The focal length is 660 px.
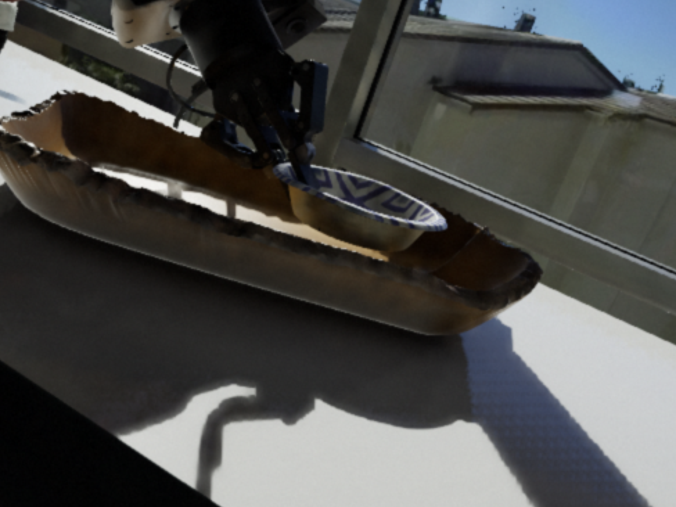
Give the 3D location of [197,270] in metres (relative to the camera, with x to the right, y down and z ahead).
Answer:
(-0.105, 0.013, 0.503)

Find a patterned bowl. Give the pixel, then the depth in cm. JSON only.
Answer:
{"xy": [370, 204], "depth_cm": 61.1}

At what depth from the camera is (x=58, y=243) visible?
466 mm

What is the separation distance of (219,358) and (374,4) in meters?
0.773

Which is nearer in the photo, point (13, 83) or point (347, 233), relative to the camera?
point (347, 233)

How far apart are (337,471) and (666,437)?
1.044 ft

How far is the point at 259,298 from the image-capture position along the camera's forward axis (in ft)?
1.620

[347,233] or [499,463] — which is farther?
[347,233]

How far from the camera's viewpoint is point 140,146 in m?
0.658

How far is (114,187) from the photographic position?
441 mm

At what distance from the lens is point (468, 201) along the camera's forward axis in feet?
3.261

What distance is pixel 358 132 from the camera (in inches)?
43.44

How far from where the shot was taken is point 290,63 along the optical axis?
56.3 centimetres

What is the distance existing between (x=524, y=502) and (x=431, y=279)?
175 millimetres

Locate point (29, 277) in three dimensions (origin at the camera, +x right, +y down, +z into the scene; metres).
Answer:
(-0.185, 0.015, 0.406)

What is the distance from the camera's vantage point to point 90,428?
0.302m

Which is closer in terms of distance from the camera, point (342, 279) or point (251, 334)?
point (251, 334)

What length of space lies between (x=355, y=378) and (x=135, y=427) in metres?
0.157
